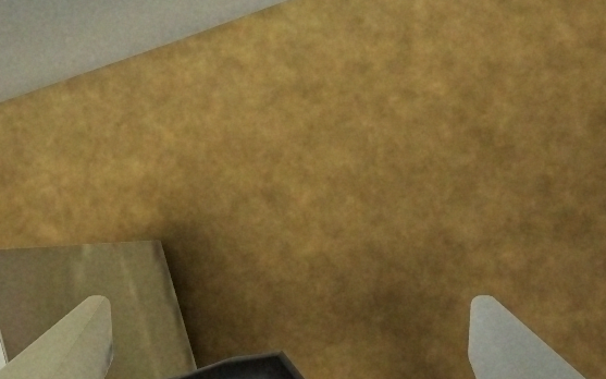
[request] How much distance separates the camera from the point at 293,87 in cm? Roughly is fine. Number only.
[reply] 42
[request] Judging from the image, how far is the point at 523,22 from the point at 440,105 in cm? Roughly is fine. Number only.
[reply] 6
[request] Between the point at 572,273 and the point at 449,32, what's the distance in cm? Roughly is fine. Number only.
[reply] 13
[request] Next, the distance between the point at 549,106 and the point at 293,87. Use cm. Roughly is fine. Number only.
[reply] 13
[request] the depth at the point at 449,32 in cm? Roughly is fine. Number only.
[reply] 41
